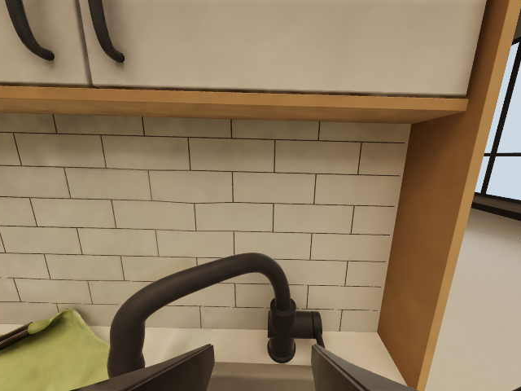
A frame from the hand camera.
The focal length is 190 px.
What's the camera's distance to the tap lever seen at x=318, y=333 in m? 0.217
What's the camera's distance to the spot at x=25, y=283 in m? 0.252
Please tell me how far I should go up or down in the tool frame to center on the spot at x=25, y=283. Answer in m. 0.071 down
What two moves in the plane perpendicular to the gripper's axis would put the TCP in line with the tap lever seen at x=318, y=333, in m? 0.056 to the right, 0.104 down
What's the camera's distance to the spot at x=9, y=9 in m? 0.119
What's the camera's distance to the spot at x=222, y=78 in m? 0.144
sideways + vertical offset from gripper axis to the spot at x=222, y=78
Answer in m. 0.035 to the left, 0.157 up
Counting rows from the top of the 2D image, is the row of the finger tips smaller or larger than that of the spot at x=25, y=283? larger
